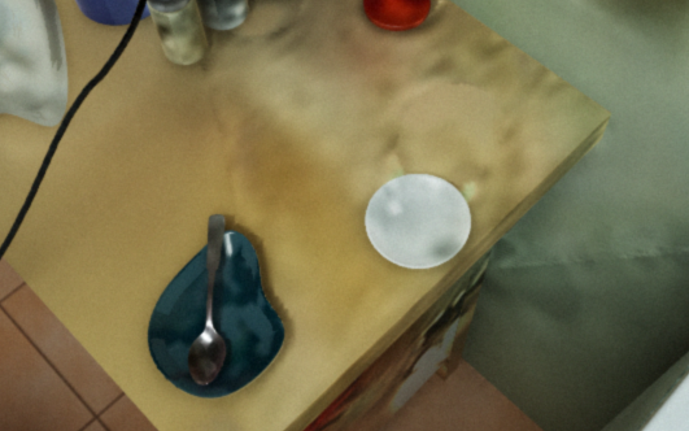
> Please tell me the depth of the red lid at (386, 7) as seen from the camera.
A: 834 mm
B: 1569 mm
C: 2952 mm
A
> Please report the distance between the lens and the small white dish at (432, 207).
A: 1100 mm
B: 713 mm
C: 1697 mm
B
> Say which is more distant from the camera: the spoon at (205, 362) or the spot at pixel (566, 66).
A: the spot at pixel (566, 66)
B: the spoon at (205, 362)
A
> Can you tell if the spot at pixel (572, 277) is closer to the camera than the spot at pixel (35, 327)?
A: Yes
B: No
A
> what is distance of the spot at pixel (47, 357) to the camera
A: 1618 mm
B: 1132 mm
A
